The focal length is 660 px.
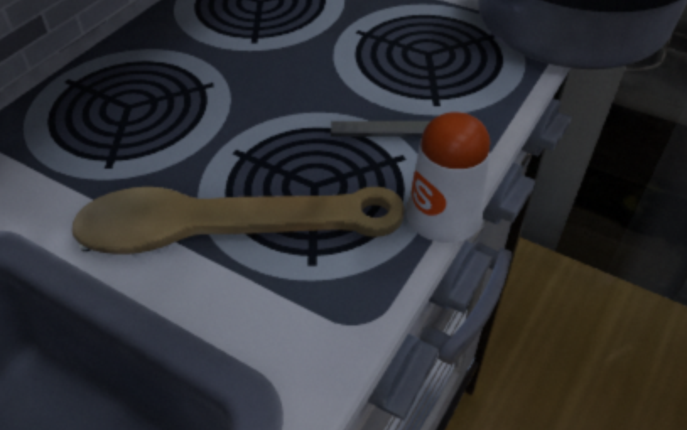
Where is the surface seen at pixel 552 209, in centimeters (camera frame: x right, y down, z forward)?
(33.3, -0.8, 106.4)

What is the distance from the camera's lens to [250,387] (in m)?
0.259

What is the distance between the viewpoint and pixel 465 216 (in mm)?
300

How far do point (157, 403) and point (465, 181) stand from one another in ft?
0.554

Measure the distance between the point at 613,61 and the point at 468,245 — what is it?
0.458 ft

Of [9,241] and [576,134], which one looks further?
[576,134]

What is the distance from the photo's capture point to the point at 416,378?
32.3cm

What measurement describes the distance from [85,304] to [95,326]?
0.011 meters

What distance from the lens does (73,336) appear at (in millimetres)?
305

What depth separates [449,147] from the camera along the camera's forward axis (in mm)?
275

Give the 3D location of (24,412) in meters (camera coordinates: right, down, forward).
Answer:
(-0.159, 0.098, 0.326)

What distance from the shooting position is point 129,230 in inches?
12.08

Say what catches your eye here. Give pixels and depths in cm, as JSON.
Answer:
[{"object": "wooden utensil", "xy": [119, 216], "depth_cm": 31.3}, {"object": "grey pot", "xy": [515, 9], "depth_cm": 38.4}, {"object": "white salt shaker", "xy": [458, 176], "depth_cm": 28.1}, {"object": "rectangular bar", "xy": [350, 130], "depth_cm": 35.8}]

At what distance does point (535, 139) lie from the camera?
1.431 ft

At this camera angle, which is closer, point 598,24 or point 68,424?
point 68,424

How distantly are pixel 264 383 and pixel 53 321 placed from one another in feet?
0.382

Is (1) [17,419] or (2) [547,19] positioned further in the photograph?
(2) [547,19]

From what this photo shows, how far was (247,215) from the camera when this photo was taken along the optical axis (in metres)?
0.311
